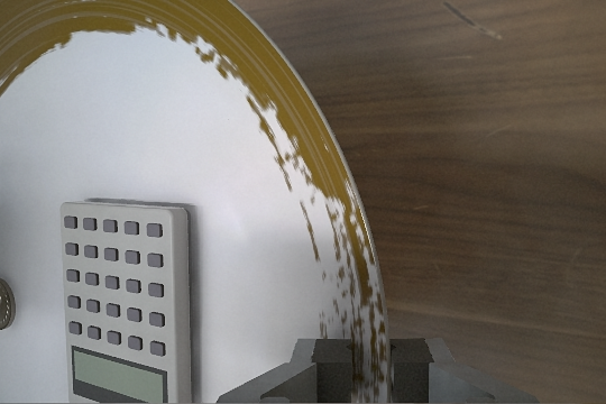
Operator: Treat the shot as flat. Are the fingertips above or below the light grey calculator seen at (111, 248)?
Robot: Below
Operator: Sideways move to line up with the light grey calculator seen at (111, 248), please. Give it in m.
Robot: 0.09 m left
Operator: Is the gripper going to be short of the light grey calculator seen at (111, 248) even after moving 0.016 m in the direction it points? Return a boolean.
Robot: True
